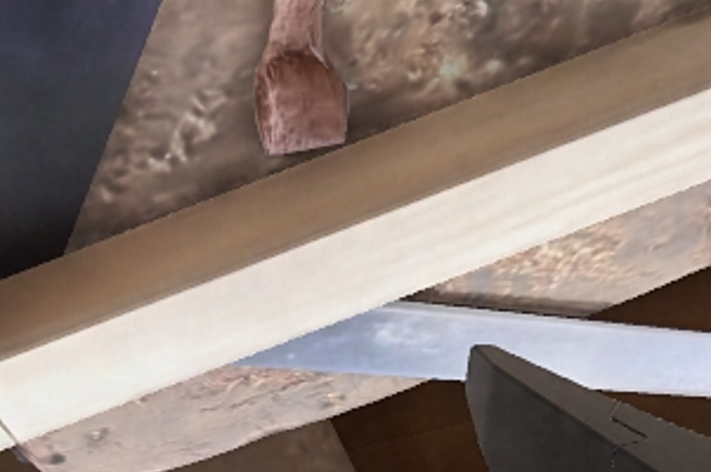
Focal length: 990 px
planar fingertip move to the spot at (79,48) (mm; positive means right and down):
(-38, -29)
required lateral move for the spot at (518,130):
right
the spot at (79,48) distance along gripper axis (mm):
97
